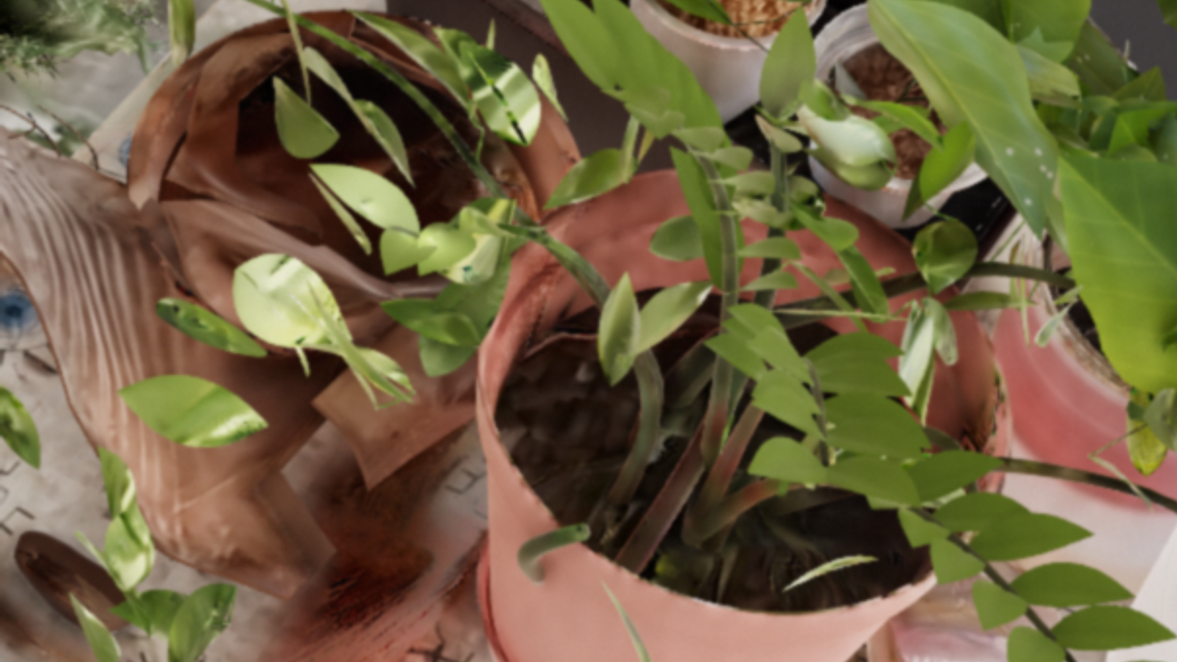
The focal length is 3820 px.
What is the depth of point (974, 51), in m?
1.730
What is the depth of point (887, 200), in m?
2.095
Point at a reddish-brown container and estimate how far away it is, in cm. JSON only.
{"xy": [256, 63], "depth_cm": 209.7}
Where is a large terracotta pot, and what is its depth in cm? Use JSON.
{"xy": [805, 495], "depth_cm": 188.7}
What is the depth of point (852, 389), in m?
1.501
